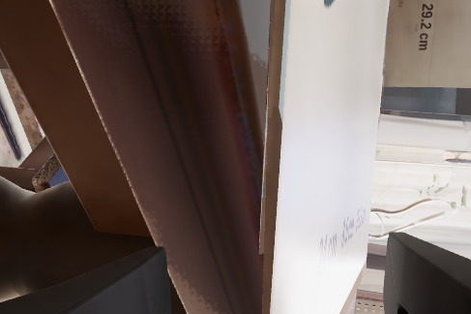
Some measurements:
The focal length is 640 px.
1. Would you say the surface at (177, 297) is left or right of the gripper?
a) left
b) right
a)
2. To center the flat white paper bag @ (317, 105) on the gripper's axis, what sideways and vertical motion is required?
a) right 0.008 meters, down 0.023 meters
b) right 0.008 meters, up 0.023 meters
b)
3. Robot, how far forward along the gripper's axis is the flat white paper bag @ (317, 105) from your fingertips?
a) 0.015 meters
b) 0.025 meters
b)
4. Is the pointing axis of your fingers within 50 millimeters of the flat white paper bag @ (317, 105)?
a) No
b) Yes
b)
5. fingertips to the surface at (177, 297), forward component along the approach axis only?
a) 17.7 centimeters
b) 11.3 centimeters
a)
